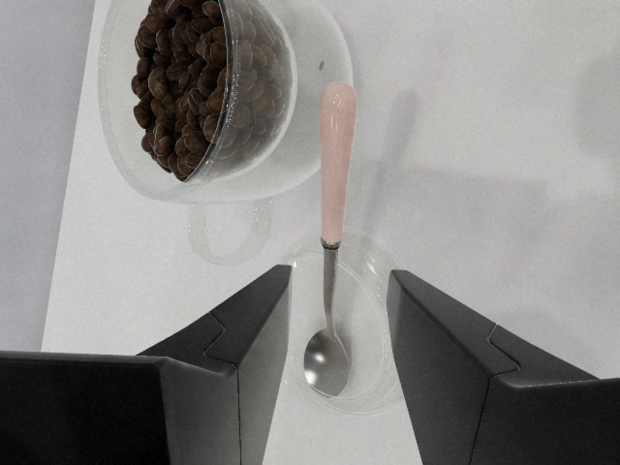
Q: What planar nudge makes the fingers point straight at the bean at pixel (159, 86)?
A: left 6.7 centimeters, up 4.4 centimeters
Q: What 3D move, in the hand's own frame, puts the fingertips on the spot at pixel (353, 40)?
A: right 1.0 centimeters, up 6.2 centimeters, forward 11.5 centimeters
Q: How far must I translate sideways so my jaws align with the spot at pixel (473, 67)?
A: right 5.2 centimeters
